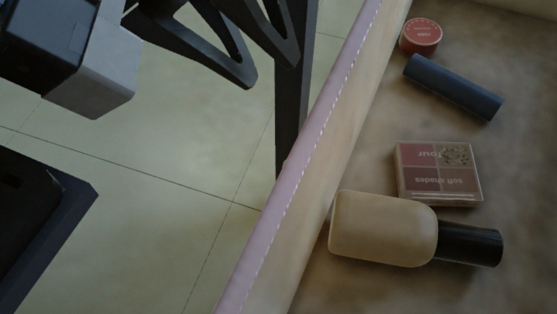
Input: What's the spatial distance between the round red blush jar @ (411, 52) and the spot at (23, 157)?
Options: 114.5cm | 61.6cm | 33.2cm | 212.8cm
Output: 33.2cm
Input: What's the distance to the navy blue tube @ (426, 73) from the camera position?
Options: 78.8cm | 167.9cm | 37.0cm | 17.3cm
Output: 37.0cm
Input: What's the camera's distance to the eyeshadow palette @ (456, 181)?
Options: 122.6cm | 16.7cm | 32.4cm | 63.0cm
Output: 32.4cm
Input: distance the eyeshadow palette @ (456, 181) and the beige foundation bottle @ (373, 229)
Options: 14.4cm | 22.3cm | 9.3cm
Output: 9.3cm
